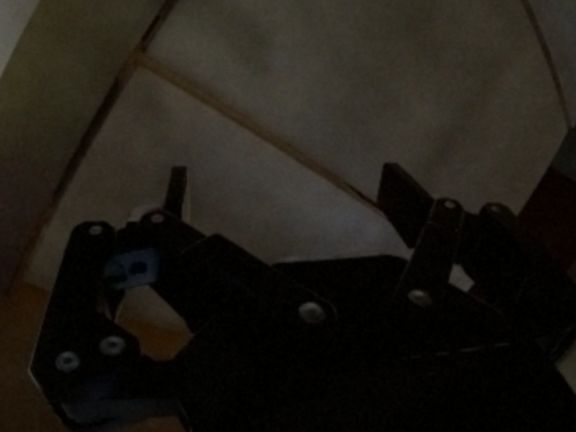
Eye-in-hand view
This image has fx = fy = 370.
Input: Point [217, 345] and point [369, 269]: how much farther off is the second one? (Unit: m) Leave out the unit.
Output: 0.025
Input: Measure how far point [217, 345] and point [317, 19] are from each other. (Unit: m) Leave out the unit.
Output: 0.156
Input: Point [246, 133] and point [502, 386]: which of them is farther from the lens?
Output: point [246, 133]
